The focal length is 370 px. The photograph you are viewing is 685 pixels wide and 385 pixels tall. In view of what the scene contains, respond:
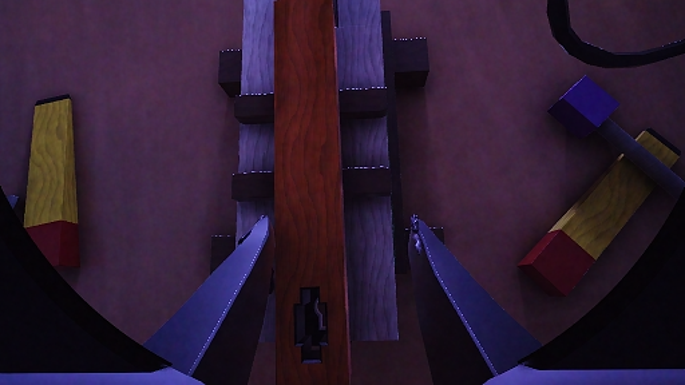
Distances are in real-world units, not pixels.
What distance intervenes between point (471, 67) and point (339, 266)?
0.196m

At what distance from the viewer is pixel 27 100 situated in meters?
0.282

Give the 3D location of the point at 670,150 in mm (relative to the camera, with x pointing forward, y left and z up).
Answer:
(242, -213, 27)

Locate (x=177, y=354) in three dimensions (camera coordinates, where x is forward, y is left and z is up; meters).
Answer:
(0.072, 0.032, -0.031)

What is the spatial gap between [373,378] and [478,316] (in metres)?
0.170

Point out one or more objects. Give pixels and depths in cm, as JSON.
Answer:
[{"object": "wedge", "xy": [575, 234], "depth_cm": 22.4}, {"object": "beam", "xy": [305, 80], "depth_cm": 15.6}, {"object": "rod", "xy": [588, 96], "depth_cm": 23.7}]

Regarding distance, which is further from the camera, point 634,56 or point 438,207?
point 438,207

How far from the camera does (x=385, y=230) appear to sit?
0.555ft

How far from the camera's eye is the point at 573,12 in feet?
0.888

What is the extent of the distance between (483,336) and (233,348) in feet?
0.184

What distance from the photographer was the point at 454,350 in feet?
0.281

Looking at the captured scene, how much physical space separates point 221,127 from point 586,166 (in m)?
0.251

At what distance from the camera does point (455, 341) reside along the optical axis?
8.4cm

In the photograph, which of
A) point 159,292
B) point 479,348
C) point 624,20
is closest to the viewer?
point 479,348

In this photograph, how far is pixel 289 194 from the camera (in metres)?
0.146

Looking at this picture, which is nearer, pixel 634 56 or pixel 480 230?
pixel 634 56

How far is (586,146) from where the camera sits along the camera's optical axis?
25.0cm

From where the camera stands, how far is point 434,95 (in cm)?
26.4
